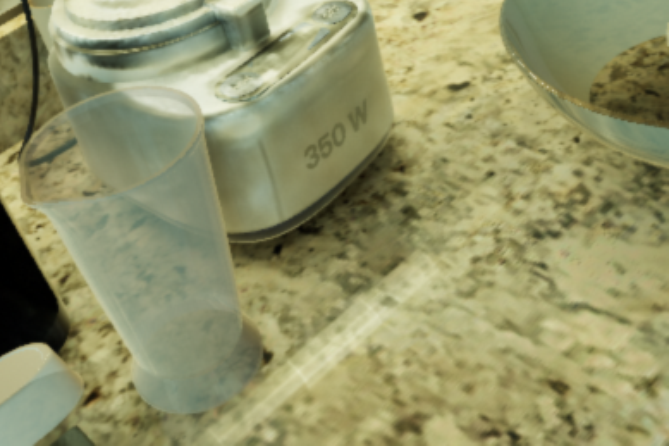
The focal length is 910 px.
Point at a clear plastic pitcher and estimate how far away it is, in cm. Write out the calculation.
Location: (169, 314)
Edges: (95, 94), (179, 413)
Size in pixels = √((179 - 95)² + (413 - 94)²) = 330 px
True size ≈ 20.2 cm
Depth = focal length × true size / size in pixels = 910 × 20.2 / 330 = 55.7 cm
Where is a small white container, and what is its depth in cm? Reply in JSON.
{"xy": [11, 390], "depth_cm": 56.3}
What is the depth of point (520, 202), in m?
0.639
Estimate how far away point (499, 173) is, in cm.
66.8
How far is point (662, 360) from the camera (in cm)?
51.2
